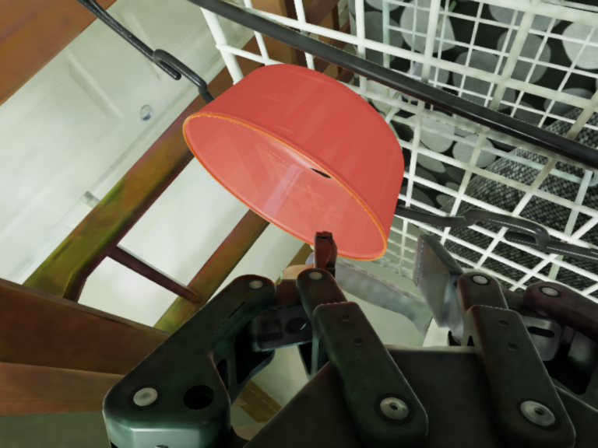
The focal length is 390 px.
Q: move needed by the fingertips to reach the surface at (x=46, y=29), gripper frame
Answer in cm. No need to be exact. Number only. Use signs: + is right and down and forward.
A: -24, -10, 19
Q: Report the depth value at the white wire shelf rack near (x=444, y=19). Answer in cm. No need to be exact. Number only.
A: 34
Q: Which side would I find the white wire shelf rack near (x=444, y=19) on relative to my fingers, left or right?
A: right
